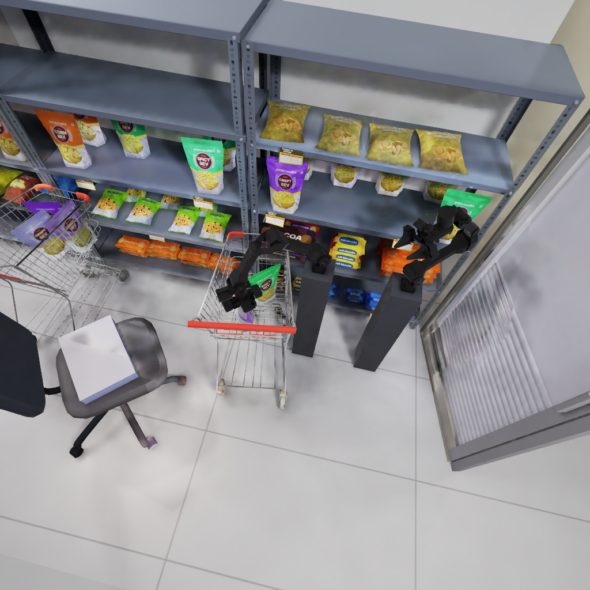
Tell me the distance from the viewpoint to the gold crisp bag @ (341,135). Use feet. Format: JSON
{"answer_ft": 5.1}
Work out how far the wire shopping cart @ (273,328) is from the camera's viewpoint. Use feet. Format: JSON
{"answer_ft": 4.5}
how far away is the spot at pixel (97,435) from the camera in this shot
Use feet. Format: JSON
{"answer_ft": 6.6}
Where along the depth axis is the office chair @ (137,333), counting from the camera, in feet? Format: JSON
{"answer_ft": 6.0}
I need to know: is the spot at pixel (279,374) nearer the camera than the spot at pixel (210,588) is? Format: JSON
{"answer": false}
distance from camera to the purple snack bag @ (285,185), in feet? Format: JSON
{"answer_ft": 5.6}
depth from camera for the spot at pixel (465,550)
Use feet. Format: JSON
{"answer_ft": 6.0}
